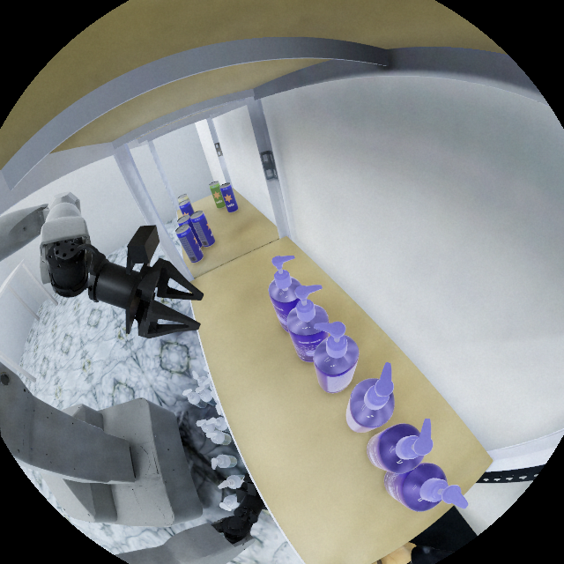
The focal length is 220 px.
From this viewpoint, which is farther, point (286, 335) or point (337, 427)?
point (286, 335)

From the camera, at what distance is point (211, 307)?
0.614m

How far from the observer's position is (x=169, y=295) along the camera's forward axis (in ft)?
1.046

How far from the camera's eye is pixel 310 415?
0.368m

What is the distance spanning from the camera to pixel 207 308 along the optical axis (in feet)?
2.017

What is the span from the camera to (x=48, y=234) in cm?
19.7

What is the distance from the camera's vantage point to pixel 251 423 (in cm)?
37.5

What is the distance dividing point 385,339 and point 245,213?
82.3 cm

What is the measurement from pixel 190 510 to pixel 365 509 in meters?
0.616

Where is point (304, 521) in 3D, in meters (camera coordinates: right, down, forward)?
(0.039, 0.414, 0.218)

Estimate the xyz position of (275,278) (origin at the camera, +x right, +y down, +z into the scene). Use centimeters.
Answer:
(-1.2, -0.7, 40.7)

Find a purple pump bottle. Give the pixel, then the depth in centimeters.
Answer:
(330,381), 32.2 centimeters

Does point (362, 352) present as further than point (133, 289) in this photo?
Yes

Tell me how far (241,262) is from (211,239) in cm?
20.2

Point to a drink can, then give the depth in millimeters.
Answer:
(186, 237), 708 millimeters

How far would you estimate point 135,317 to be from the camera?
0.882ft

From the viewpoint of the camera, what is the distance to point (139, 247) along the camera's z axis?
0.195m

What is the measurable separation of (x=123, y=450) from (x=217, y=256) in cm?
79.2

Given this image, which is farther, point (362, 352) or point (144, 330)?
point (362, 352)
